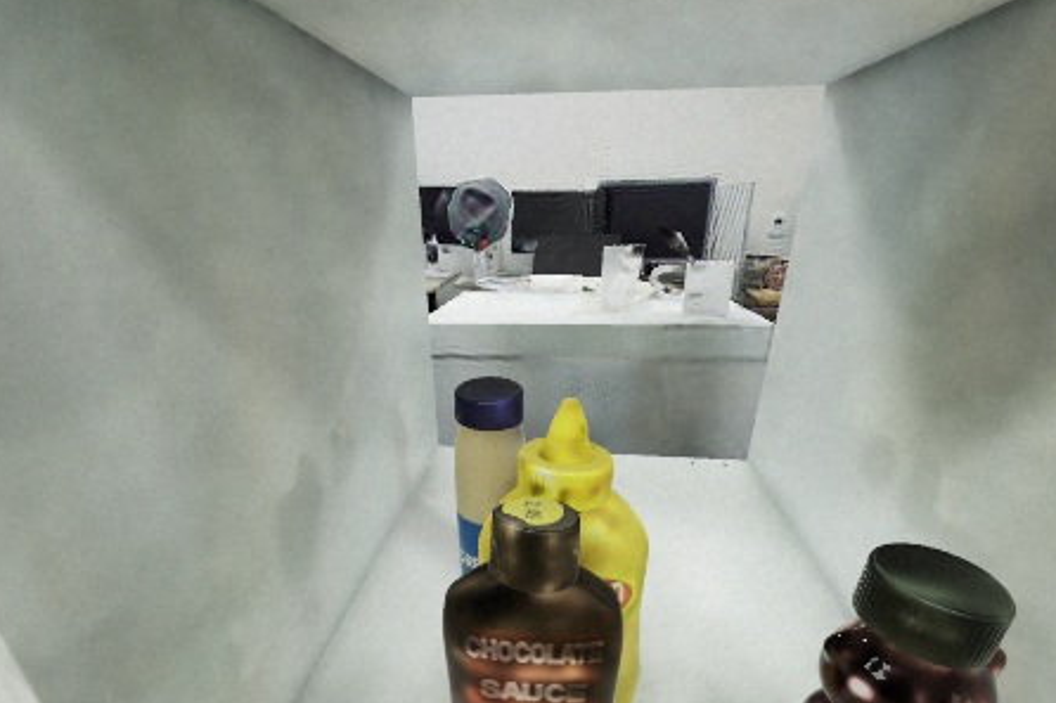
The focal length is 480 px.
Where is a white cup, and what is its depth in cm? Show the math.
Position in the image: (623, 261)
Endpoints: (622, 246), (622, 309)
Size in pixels = 309 - 246 = 63 px
Physical size ≈ 9.4 cm
Depth = focal length * physical size / size in pixels = 480 * 9.4 / 63 = 71.6 cm
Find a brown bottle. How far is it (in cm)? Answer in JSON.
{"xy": [555, 647], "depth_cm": 17.0}
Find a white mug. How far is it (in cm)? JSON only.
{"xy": [704, 282], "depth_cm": 69.3}
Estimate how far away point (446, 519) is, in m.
0.41
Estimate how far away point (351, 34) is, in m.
0.25
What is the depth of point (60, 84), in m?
0.13
